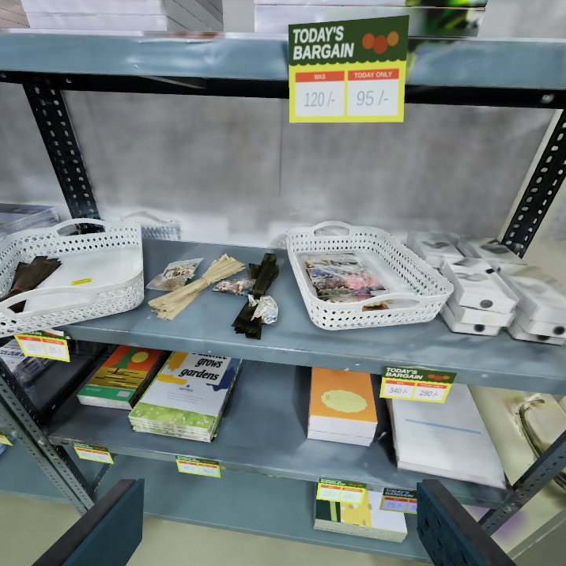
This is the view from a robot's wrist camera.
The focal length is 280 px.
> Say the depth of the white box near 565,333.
Around 426mm.
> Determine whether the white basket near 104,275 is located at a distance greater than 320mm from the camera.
Yes.
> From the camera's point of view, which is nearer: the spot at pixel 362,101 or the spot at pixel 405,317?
The spot at pixel 362,101.
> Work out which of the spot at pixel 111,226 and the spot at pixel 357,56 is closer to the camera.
The spot at pixel 357,56.
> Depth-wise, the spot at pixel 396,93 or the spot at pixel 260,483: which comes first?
The spot at pixel 396,93.
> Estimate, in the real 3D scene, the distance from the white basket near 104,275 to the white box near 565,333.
Around 855mm.
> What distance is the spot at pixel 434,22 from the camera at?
Around 248mm.
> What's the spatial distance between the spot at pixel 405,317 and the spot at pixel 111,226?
Around 712mm.
